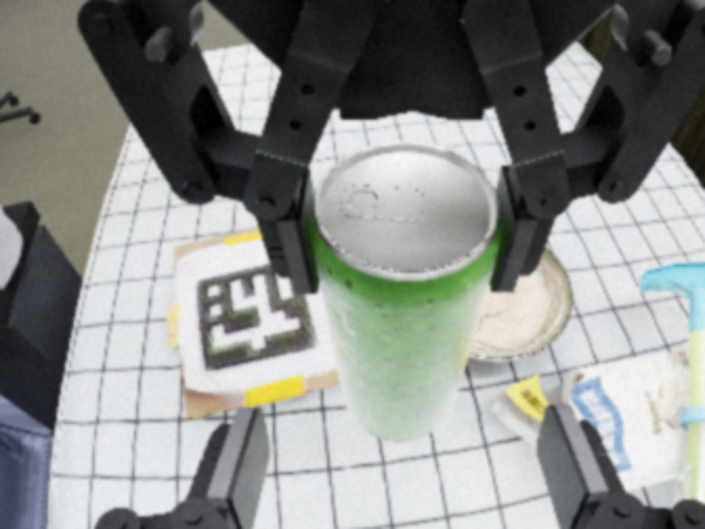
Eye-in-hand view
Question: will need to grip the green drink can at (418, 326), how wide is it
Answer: 4.9 centimeters

